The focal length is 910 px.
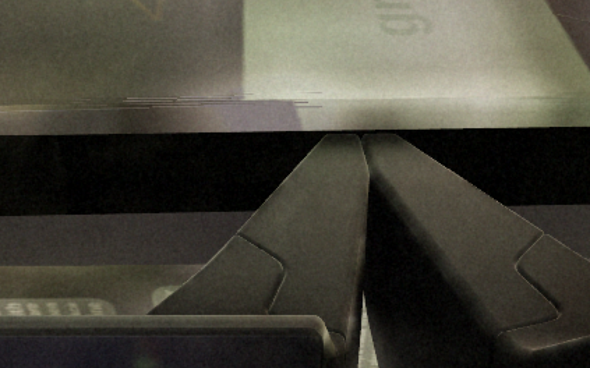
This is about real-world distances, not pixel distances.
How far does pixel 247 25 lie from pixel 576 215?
0.172 feet

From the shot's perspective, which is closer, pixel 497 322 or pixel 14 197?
pixel 497 322

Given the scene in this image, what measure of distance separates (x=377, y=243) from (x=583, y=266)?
2.8 cm

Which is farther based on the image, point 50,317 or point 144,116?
point 144,116

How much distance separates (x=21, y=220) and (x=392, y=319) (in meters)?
0.060

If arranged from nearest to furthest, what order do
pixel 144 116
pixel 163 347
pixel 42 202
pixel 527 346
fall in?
pixel 163 347 → pixel 527 346 → pixel 144 116 → pixel 42 202

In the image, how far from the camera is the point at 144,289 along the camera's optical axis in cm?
12.6

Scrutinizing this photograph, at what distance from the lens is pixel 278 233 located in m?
0.078

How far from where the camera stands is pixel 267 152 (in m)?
0.219

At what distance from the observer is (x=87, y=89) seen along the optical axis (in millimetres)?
104

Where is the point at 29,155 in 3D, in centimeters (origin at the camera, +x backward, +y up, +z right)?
(-18.8, 0.6, -5.5)

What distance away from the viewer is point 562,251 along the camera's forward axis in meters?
0.074

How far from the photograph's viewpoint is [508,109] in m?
0.104

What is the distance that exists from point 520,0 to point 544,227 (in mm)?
31

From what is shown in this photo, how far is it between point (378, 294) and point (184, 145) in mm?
127

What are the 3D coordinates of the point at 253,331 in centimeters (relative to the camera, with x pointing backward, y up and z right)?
(-3.7, -0.6, -0.2)

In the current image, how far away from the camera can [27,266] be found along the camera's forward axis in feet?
0.397

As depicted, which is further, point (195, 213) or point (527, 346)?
point (195, 213)

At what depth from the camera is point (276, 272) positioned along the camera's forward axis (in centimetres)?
7.0

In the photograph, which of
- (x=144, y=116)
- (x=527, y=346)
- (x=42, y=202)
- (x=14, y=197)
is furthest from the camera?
(x=42, y=202)

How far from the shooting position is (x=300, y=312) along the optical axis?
6.3 cm

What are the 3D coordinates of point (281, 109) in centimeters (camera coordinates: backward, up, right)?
(-10.3, 0.8, -0.2)
